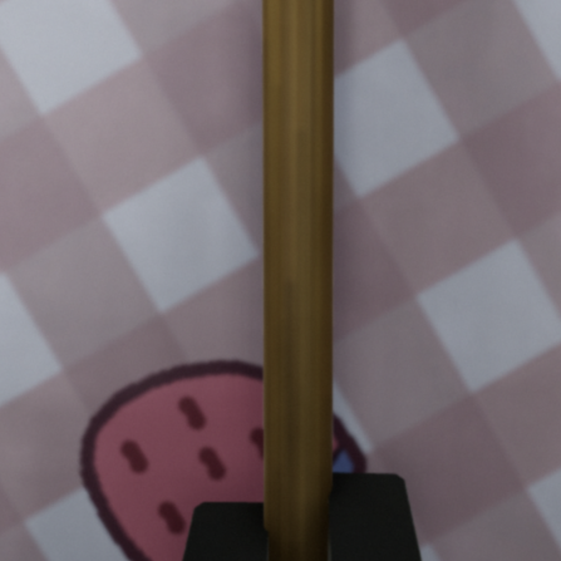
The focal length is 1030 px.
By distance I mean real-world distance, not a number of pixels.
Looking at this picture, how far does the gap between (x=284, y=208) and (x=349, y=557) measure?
0.101ft

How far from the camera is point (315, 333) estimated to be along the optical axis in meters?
0.095

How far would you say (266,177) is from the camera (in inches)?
3.69

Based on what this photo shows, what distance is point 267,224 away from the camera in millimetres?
94

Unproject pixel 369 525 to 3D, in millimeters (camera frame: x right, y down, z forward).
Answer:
(8, 22, 94)

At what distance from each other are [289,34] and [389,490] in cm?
4.3

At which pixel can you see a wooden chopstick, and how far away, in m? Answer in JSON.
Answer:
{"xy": [303, 457], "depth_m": 0.097}

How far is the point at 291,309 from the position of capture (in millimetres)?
95

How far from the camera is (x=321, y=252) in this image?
94 mm

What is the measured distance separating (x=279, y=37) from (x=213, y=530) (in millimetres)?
46

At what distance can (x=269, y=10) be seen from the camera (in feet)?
0.299

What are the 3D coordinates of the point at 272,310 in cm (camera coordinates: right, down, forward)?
(-0.1, 0.3, 9.5)

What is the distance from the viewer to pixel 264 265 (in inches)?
3.75

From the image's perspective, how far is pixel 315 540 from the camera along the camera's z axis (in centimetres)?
9.8
